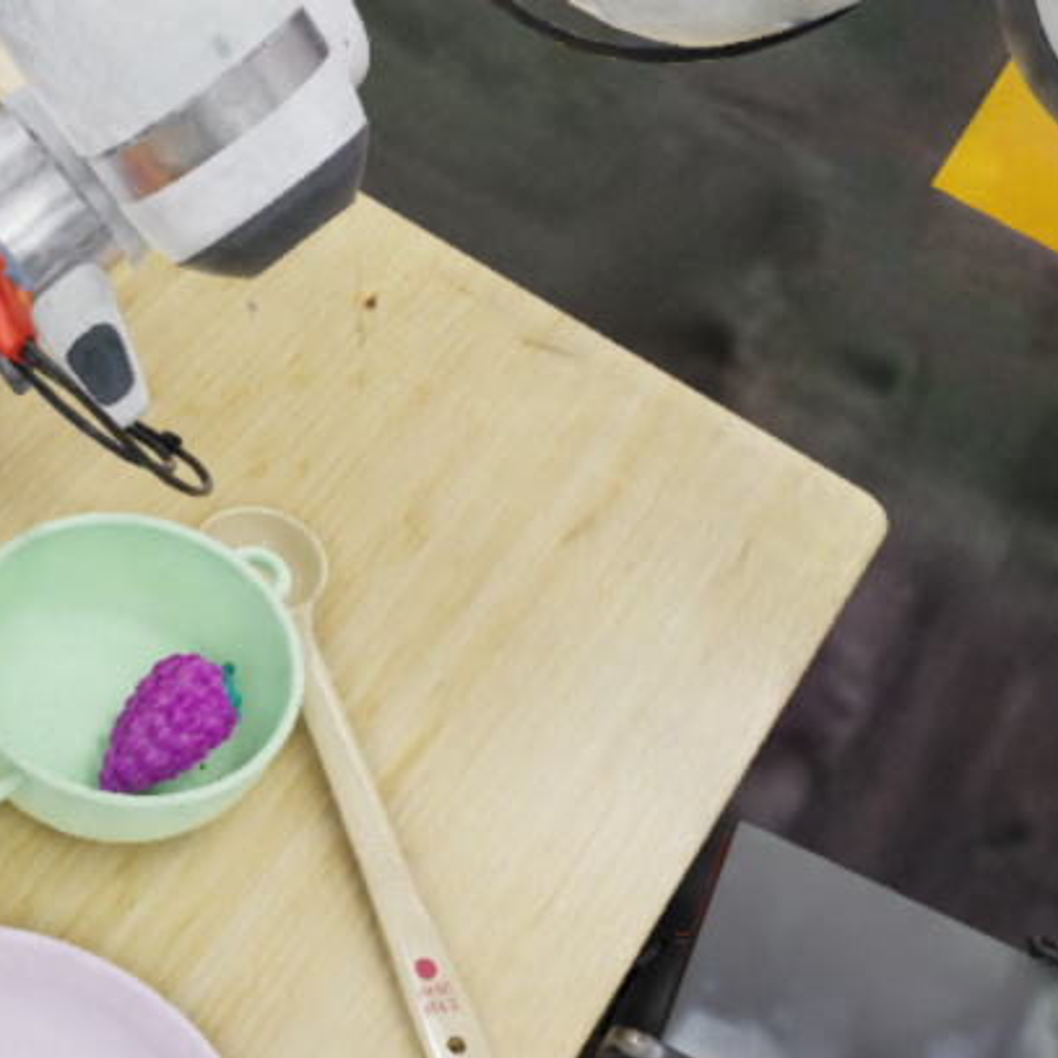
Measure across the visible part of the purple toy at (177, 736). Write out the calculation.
Actual size ~ 4.4 cm
Edge pixels: (130, 694), (205, 760)
Size in the image = sqrt((205 - 130)**2 + (760 - 694)**2) = 100 px
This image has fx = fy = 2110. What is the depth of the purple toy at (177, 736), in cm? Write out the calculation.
Depth = focal length * actual size / size in the image = 2110 * 4.4 / 100 = 92.8 cm
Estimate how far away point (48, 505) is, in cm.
102.2
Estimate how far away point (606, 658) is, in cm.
103.8
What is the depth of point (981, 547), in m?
2.315
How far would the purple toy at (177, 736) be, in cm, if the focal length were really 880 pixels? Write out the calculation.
Depth = focal length * actual size / size in the image = 880 * 4.4 / 100 = 38.7 cm
